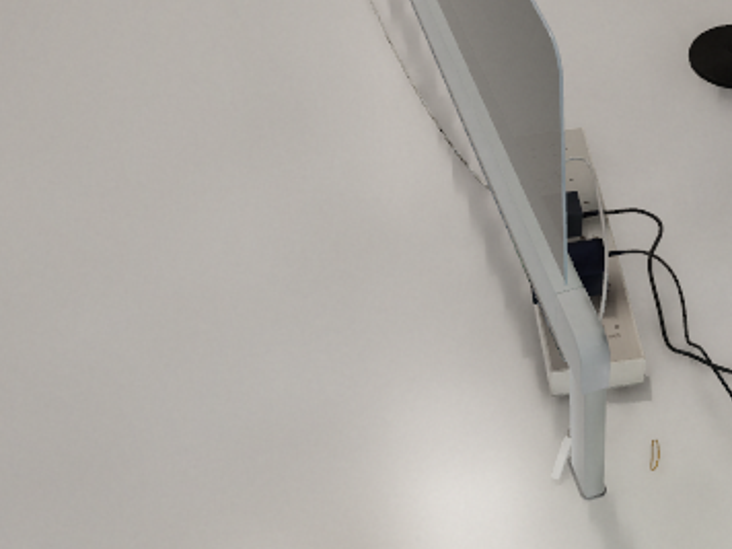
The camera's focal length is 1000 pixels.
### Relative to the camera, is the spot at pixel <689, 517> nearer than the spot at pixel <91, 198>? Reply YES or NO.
YES.

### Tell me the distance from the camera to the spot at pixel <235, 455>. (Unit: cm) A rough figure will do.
88 cm.

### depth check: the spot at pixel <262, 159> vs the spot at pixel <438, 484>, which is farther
The spot at pixel <262, 159>.

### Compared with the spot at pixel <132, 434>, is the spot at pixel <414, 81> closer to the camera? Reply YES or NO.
NO.

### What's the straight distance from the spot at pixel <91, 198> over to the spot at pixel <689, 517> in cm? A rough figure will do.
71 cm.

